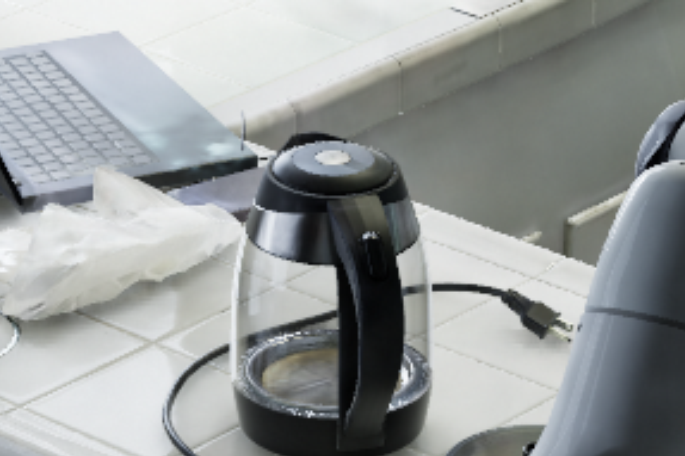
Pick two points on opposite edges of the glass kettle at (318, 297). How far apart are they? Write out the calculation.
Physical span ≈ 15.4 cm
Opposite edges: (231, 297), (431, 297)
Span in pixels = 431 − 231 = 200 px
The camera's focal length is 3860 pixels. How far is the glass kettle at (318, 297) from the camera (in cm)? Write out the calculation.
Depth = focal length × physical span ÷ span in pixels = 3860 × 15.4 ÷ 200 = 297.2 cm
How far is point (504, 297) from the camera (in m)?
3.202
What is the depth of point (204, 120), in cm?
354.3
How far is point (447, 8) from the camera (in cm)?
385.7
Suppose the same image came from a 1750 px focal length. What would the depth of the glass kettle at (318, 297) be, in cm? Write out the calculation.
Depth = focal length × physical span ÷ span in pixels = 1750 × 15.4 ÷ 200 = 134.8 cm
